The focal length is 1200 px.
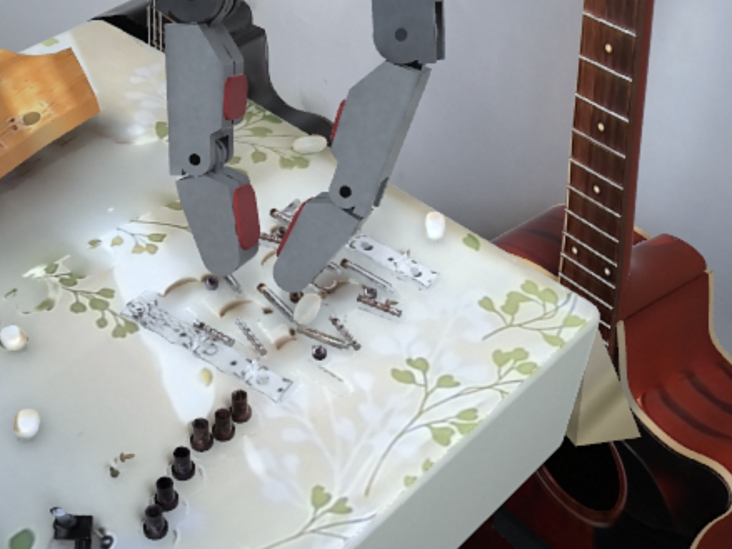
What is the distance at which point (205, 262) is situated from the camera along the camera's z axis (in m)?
0.589

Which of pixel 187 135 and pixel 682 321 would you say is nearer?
pixel 187 135

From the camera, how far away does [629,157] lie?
751 millimetres

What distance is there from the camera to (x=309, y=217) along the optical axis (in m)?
0.573

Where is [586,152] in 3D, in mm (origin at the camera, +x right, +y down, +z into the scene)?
(142, -79, 777)

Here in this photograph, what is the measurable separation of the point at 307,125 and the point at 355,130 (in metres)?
0.594

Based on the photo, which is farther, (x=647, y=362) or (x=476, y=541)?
(x=476, y=541)

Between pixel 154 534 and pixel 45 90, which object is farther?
pixel 45 90

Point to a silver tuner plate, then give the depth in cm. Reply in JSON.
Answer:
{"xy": [232, 367], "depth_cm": 60.6}

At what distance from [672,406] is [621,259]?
0.443 ft

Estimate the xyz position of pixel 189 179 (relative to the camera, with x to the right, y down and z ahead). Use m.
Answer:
(-0.085, -0.046, 0.580)

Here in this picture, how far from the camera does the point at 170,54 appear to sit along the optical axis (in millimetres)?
567

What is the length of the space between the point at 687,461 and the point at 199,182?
0.432 m

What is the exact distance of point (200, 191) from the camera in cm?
58.1

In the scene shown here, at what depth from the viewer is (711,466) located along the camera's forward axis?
32.14 inches

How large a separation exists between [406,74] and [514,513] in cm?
60.7

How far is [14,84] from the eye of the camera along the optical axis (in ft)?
2.330

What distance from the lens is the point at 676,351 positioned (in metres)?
0.887

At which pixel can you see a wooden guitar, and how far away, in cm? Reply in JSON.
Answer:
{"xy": [9, 130], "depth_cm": 68.4}
